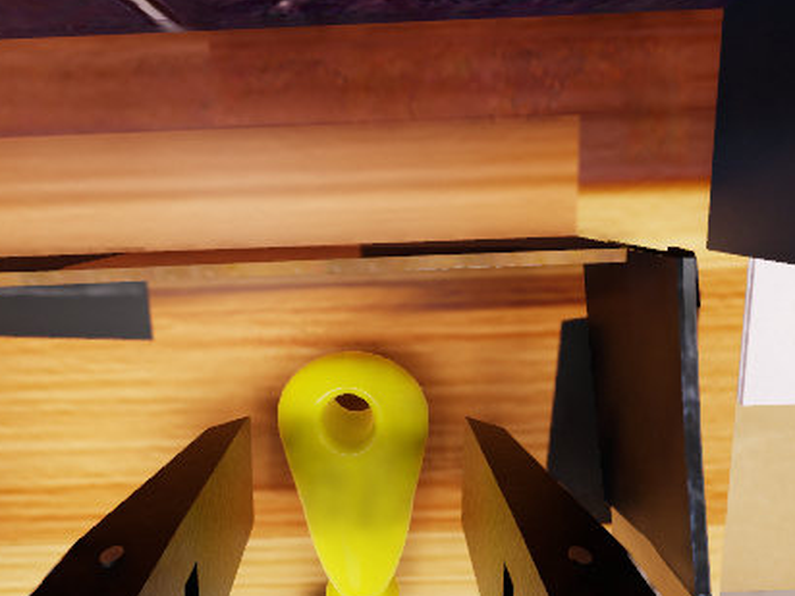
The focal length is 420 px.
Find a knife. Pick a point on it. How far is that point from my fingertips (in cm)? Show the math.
Where the fingertips would meet: pixel (357, 469), depth ~ 9.2 cm
Knife: pixel (359, 515), depth ~ 8.5 cm
Ahead = object depth - fingertip depth = 8.5 - 9.2 = -0.7 cm
Right of the fingertips ~ 0.1 cm
Down from the fingertips ~ 0.6 cm
Total distance = sqrt(ahead**2 + right**2 + down**2) = sqrt((-0.7)**2 + 0.1**2 + 0.6**2) = 0.9 cm
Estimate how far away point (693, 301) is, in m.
0.068
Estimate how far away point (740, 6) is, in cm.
8.2
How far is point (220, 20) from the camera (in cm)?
8.3
